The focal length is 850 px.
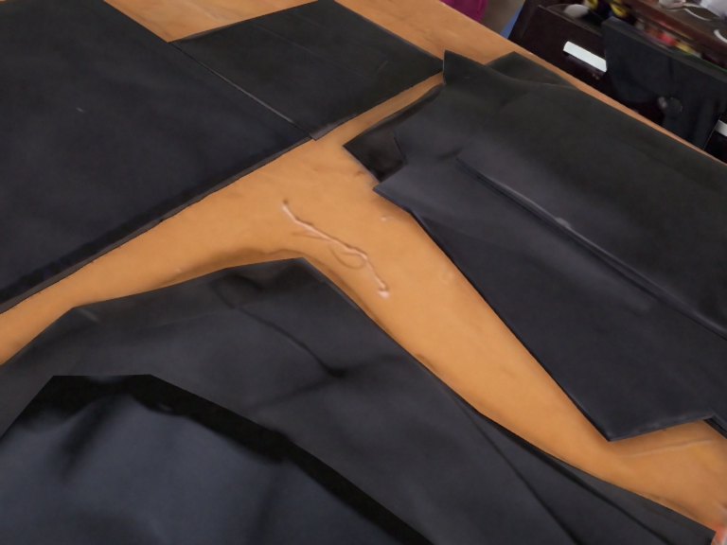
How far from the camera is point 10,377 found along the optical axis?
369 mm

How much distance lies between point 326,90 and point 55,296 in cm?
31.6

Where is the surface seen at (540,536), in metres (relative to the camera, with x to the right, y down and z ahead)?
(0.082, 0.122, 0.394)

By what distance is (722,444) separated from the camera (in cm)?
49.7

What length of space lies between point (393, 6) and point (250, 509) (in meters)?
0.634

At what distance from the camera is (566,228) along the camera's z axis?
1.939ft

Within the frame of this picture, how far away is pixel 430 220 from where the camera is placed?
0.566 meters

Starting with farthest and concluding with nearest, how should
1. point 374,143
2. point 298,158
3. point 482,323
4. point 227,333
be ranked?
point 374,143 > point 298,158 > point 482,323 > point 227,333

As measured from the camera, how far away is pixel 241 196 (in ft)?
1.747

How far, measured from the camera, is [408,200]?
0.573 meters

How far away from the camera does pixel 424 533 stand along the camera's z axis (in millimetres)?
376

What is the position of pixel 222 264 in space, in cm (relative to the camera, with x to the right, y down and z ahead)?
(-7.9, -0.5, 47.9)

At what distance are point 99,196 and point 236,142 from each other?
11.7 centimetres

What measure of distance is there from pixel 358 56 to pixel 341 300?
328 millimetres

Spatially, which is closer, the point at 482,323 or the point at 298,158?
the point at 482,323

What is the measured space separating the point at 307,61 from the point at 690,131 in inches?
42.18

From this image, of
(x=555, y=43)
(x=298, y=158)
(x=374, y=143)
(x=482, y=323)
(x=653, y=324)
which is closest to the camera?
(x=482, y=323)

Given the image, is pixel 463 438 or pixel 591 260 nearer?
pixel 463 438

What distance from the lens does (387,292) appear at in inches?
19.91

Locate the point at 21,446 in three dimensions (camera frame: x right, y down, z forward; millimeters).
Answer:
(-130, 66, 321)

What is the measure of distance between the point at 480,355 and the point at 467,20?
1.648ft

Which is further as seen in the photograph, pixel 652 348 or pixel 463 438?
pixel 652 348

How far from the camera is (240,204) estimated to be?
52.6 cm
